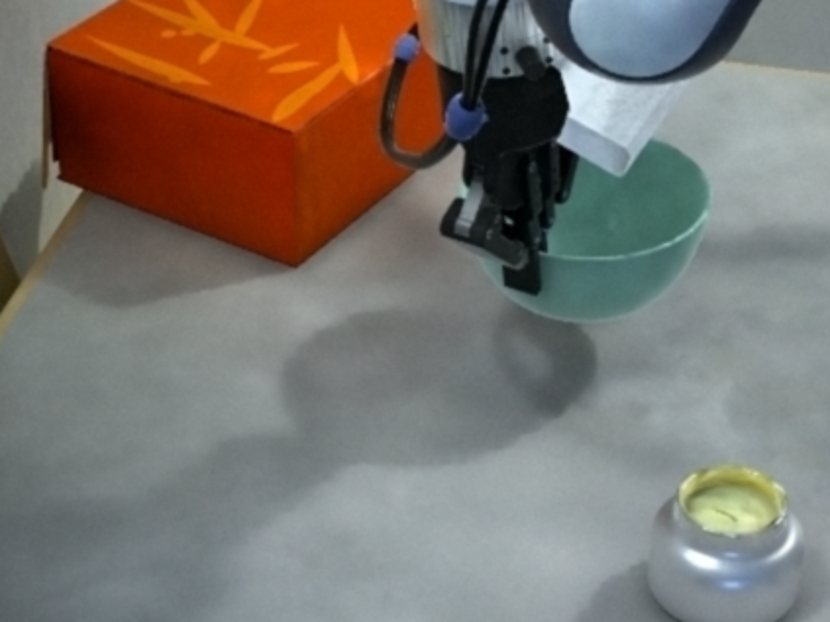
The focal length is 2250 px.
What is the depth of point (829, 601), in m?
1.211
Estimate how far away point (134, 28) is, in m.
1.489
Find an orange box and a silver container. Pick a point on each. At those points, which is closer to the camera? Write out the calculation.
Orange box: at (193, 67), depth ~ 145.1 cm
Silver container: at (740, 517), depth ~ 119.2 cm
Depths: 119.2 < 145.1
Answer: silver container
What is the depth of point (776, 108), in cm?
164.9
